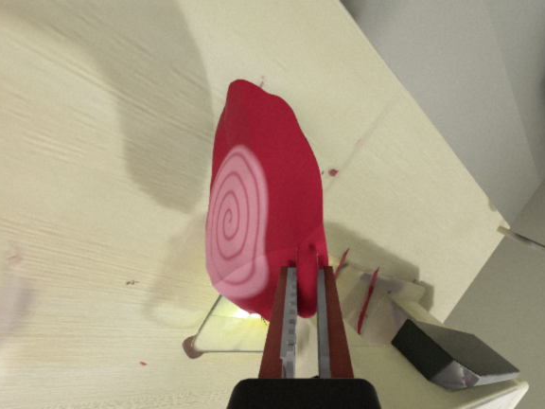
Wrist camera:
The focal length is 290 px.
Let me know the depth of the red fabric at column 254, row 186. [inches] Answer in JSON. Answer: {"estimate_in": 6.7}
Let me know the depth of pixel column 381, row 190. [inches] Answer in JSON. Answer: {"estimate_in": 16.0}
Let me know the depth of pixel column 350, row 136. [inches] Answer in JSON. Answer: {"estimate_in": 13.5}
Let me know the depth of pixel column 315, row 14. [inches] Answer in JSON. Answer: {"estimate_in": 10.5}
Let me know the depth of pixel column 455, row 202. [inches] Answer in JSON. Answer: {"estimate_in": 20.3}
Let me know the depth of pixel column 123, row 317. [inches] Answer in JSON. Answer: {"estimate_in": 12.3}
